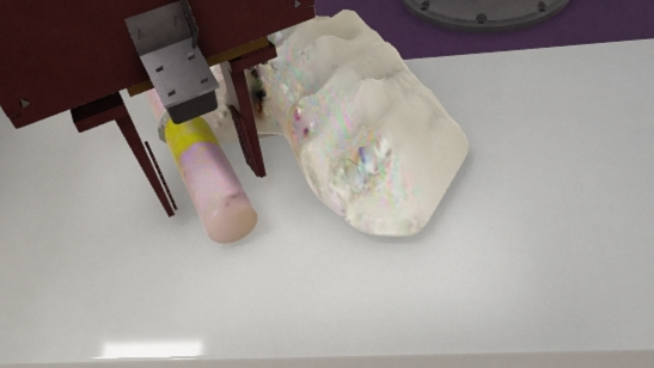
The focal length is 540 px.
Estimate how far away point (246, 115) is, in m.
0.31
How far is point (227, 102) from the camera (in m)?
0.35
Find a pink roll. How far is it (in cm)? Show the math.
Position in the image: (193, 147)
Opposite edges: (186, 188), (231, 166)
Size in pixels = √((231 - 186)² + (188 - 166)²) = 50 px
Real size ≈ 3.1 cm
Distance from the camera = focal length × real size / size in pixels = 540 × 3.1 / 50 = 33.5 cm
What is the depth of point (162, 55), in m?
0.26
